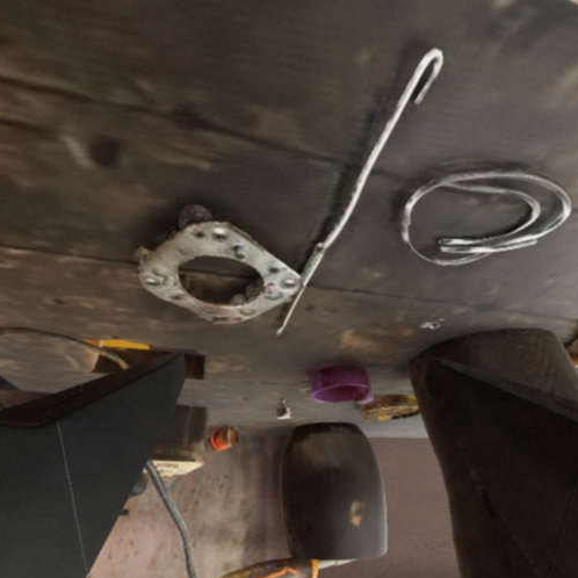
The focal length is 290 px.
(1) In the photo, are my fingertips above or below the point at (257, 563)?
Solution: above
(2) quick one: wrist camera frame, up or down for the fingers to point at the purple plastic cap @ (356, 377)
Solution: down
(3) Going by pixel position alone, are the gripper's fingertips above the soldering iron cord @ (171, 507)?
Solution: yes
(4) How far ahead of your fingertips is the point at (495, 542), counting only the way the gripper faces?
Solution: 1.1 in
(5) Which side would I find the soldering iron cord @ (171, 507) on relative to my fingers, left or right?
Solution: left
